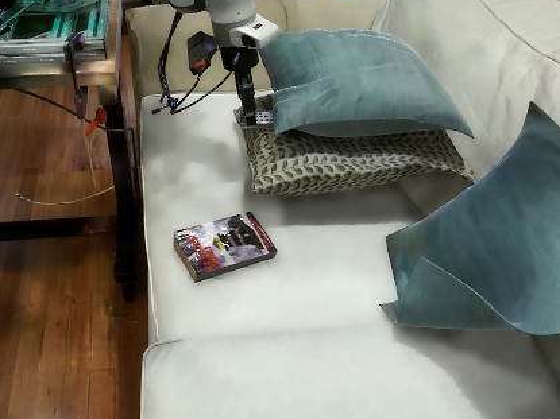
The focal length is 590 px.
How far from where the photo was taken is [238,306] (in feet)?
3.413

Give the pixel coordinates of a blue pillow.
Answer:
[324, 86]

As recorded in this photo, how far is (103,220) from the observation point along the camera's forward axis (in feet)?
5.921

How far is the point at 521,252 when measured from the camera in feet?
2.889

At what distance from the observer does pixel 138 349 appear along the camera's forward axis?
5.070 feet

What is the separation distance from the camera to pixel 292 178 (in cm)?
113.8

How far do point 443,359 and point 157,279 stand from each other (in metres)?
0.531

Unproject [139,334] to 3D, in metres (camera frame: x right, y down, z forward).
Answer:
(-0.388, 0.347, 1.586)

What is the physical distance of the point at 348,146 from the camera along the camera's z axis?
1235 millimetres

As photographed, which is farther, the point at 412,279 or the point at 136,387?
the point at 136,387

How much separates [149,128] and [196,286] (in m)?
0.621

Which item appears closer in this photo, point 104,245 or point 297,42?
point 297,42

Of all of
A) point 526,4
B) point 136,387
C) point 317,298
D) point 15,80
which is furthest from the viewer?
point 136,387

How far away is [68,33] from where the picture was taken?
126.5 centimetres

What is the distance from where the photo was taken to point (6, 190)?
6.815 ft

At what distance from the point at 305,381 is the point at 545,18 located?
33.83 inches

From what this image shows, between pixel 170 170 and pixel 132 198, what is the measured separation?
398mm

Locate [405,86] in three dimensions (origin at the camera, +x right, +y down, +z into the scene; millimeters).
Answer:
(240, -236, 1173)
